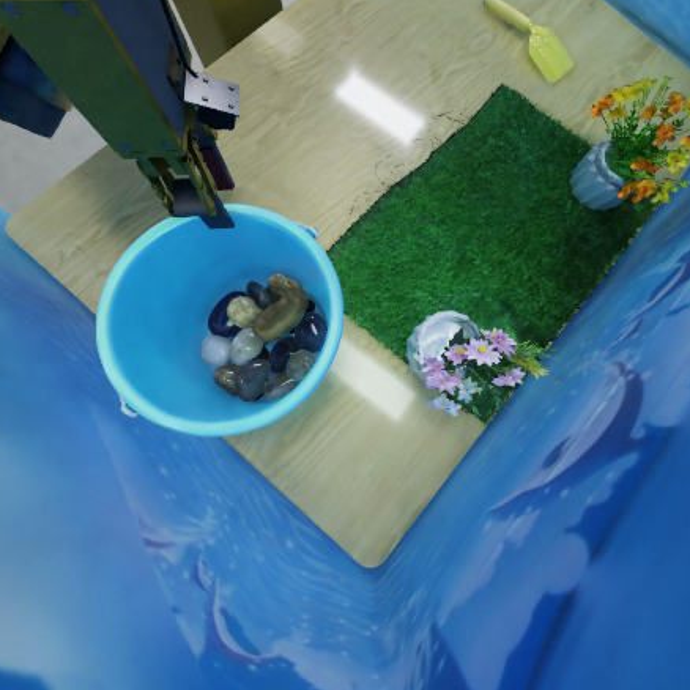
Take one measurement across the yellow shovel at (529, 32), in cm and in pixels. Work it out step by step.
Physical span ~ 16.9 cm
Edge pixels: (501, 0), (565, 73)
Apparent span = sqrt((565 - 501)**2 + (73 - 0)**2) = 97 px
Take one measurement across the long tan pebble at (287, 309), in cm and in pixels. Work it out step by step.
Physical span ~ 7.9 cm
Edge pixels: (259, 338), (305, 293)
Apparent span = sqrt((305 - 259)**2 + (338 - 293)**2) = 64 px
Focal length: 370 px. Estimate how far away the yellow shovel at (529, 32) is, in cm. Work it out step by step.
Distance = focal length * physical span / apparent span = 370 * 16.9 / 97 = 64.5 cm
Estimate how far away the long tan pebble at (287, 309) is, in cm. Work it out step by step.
Distance = focal length * physical span / apparent span = 370 * 7.9 / 64 = 45.7 cm
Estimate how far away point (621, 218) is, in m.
0.598
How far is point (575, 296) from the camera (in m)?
0.559
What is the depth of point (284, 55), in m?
0.617
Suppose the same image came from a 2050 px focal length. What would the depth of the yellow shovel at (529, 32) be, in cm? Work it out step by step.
Distance = focal length * physical span / apparent span = 2050 * 16.9 / 97 = 357.2 cm
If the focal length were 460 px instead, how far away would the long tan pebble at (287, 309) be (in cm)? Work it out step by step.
Distance = focal length * physical span / apparent span = 460 * 7.9 / 64 = 56.8 cm
